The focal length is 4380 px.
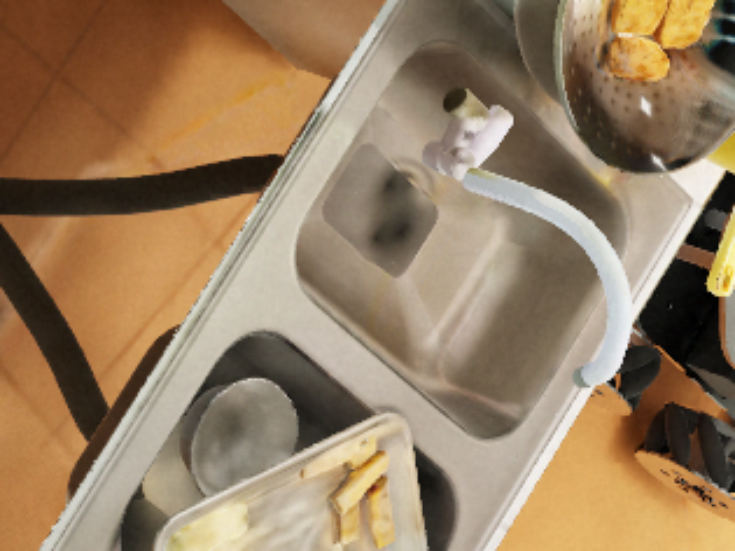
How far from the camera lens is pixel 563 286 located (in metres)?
4.556

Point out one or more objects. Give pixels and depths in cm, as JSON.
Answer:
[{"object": "fried food strips", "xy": [379, 465], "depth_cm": 438.9}, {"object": "white tap", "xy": [460, 138], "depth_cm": 411.2}, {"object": "metal strainer", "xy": [633, 115], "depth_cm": 431.6}]

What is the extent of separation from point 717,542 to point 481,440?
1381mm

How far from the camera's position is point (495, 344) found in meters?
4.558

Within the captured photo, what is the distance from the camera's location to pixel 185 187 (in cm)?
460.0

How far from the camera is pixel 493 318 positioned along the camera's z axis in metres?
4.574

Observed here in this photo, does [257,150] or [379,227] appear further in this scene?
[257,150]

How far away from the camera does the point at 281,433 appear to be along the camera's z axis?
14.478ft

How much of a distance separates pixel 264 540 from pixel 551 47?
0.562m

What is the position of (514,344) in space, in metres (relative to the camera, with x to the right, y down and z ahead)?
(0.153, 0.072, 4.549)

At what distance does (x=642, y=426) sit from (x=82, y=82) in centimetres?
107.1

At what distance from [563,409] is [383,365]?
0.262m

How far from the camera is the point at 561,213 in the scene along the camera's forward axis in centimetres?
399.7

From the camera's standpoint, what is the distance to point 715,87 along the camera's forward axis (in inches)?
172.07

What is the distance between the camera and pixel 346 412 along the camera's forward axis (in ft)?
14.419

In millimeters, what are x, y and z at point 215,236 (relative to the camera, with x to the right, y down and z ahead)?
(-177, -45, 5107)
